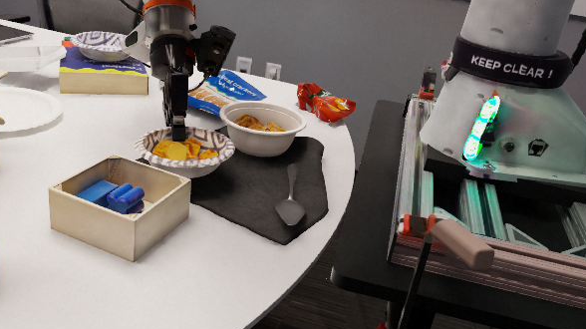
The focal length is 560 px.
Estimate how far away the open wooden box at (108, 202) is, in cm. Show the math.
Real size ≈ 16.8 cm
Opposite edges: (52, 184), (177, 226)
Size in pixels = √((177 - 52)² + (226 - 184)²) = 132 px
Depth = focal length · real size / size in pixels = 560 · 16.8 / 132 = 71.3 cm
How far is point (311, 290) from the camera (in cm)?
187.1
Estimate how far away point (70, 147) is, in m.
0.94
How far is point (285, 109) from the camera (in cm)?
104.6
